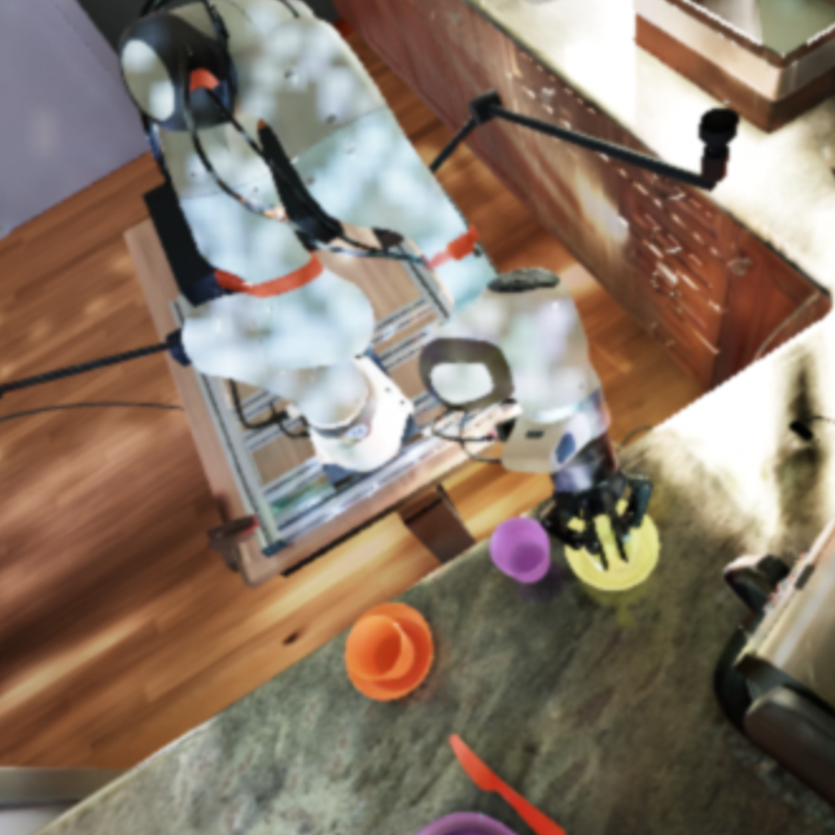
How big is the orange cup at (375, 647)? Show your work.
Actual size ≈ 8.8 cm
Edge pixels: (345, 647), (413, 647)
Apparent size = 413 − 345 = 68 px
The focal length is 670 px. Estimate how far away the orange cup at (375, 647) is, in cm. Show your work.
Distance from the camera = focal length × actual size ÷ apparent size = 670 × 8.8 ÷ 68 = 86.7 cm
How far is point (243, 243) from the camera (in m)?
0.777
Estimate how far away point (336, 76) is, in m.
0.607
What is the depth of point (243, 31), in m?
0.636
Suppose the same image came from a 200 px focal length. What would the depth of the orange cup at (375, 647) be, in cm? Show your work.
Distance from the camera = focal length × actual size ÷ apparent size = 200 × 8.8 ÷ 68 = 25.9 cm
